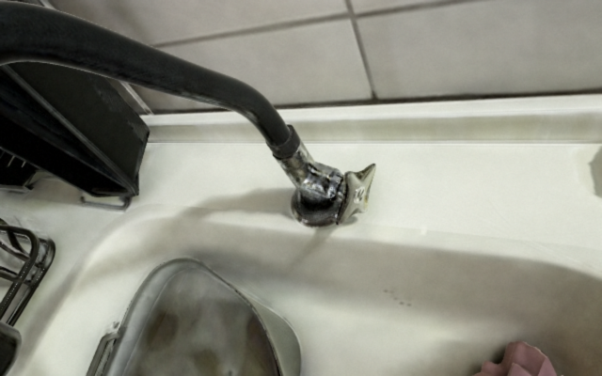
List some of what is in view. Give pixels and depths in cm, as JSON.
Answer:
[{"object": "black rectangular container", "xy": [47, 148], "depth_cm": 37.4}, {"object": "tap handle", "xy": [351, 202], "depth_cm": 25.9}, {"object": "dark metal rack", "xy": [4, 307], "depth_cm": 34.8}, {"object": "black metal rack", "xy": [30, 289], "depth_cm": 37.8}]

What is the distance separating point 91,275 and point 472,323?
361 millimetres

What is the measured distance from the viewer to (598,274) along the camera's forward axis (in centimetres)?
22.3

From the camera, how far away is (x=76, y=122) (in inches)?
13.26

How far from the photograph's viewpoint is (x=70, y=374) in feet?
1.209

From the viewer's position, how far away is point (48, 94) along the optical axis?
1.031ft

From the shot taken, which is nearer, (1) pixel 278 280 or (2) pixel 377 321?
(2) pixel 377 321

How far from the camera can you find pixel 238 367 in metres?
0.317

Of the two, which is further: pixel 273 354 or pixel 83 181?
pixel 83 181

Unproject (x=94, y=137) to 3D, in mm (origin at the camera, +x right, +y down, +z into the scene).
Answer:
(-192, -47, 353)

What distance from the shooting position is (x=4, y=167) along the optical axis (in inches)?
20.04

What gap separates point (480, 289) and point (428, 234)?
5.6 centimetres

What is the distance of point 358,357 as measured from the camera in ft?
1.087

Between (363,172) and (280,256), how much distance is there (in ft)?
0.426

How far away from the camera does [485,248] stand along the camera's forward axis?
252 mm

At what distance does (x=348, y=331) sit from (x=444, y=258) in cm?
12.6

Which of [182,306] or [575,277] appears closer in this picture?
[575,277]

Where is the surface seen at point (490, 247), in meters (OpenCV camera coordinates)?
(0.125, 0.039, 0.251)
